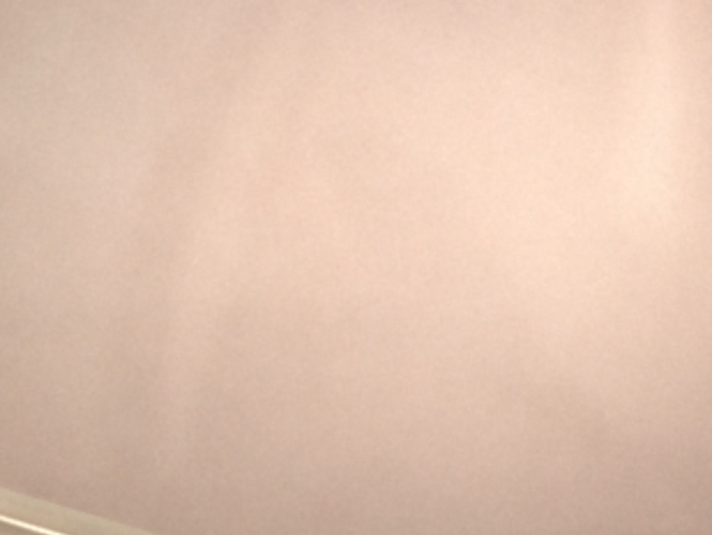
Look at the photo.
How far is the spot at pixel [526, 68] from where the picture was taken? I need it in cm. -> 11.4 cm.
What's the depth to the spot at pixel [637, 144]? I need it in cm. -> 11.3 cm.
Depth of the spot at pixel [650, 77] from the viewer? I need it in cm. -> 11.5 cm.
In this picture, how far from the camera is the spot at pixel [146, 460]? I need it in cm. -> 9.6 cm.
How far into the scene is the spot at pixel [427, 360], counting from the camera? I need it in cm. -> 10.2 cm.
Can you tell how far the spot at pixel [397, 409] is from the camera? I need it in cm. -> 10.1 cm.
